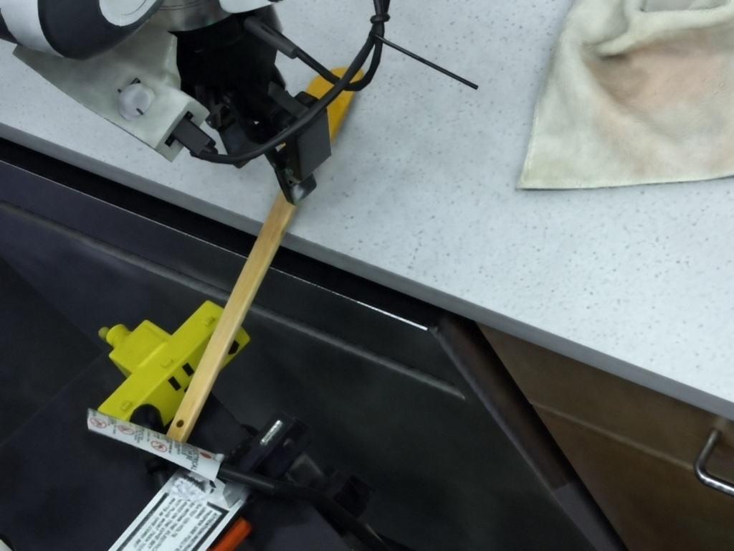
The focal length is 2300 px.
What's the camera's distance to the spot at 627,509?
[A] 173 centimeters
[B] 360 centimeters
[A]

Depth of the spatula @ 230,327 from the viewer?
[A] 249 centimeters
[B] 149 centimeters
[B]

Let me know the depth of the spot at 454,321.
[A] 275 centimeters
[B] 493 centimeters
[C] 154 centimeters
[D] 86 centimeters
[C]

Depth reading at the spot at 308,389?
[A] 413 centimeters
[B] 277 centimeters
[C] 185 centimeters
[C]

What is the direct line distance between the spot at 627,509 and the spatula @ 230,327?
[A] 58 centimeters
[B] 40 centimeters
[B]

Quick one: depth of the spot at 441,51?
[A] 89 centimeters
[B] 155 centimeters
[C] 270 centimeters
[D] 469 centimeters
[B]

